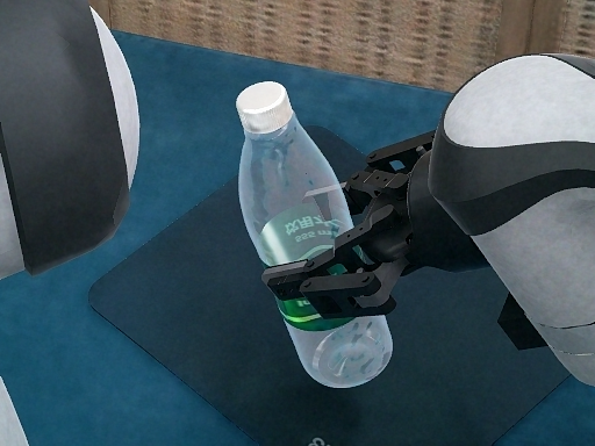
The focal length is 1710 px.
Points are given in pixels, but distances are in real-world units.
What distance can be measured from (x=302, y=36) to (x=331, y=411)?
70.4 cm

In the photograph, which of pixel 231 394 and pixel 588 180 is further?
pixel 231 394

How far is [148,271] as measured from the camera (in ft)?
4.133

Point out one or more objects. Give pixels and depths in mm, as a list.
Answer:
- clear water bottle (286, 159): 1013 mm

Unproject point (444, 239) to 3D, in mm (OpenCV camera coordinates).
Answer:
(83, 10, 969)

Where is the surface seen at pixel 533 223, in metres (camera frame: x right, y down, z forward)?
(0.109, 0.000, 0.785)

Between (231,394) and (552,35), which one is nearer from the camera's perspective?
(231,394)

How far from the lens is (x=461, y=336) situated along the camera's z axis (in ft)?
4.013

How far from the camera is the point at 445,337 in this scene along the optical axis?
122.2 centimetres

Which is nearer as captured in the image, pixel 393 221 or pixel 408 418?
pixel 393 221

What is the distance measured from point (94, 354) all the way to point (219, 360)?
8.9cm

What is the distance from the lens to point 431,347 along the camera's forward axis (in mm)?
1216

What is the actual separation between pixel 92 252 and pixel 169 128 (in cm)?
13.8

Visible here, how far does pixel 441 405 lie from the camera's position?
118.4 cm

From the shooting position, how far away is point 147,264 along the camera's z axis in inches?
49.77

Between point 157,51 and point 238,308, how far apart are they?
0.913ft

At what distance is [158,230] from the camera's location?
1288 mm

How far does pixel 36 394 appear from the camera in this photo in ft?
3.909
